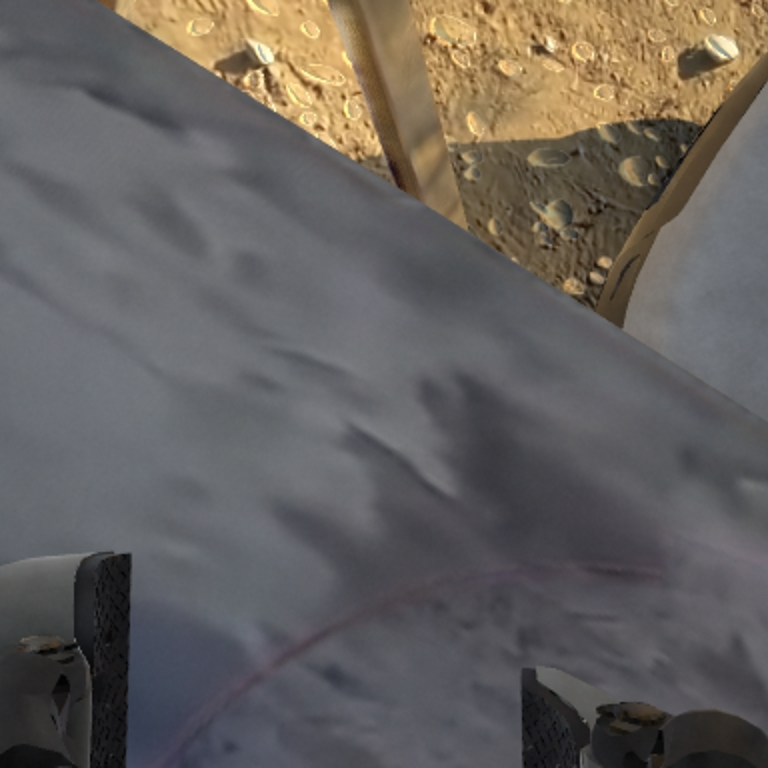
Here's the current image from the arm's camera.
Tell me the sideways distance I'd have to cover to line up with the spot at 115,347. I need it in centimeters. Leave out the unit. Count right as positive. -6
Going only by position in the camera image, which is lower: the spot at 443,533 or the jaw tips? the jaw tips
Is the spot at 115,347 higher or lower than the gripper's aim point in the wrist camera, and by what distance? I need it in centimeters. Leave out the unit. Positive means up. 8
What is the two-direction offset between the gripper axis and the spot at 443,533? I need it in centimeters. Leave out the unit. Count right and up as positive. 4, 2
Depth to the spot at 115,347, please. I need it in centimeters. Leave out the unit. 21
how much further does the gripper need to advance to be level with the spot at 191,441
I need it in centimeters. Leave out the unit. 8
